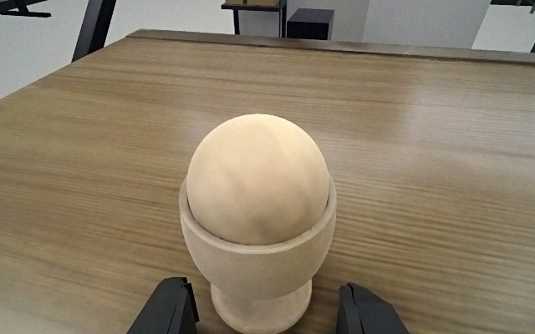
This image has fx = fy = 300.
How much more forward travel do the fingers need to be level with the point at (425, 269)?

2.2 cm

Is the point at (143, 185) positioned less than 4 cm from the arm's fingertips? Write 1 for yes and 0 for no.

0

Is the point at (173, 237) beyond where the jaws end up after a 5 cm advance along their pointing direction? Write 1 for yes and 0 for no.

0

Which way, and how far, should the hand shift sideways to be centered on the point at (425, 269)?

right: 7.0 cm

Which way must you shift to be aligned with the point at (173, 237): left or right?

left

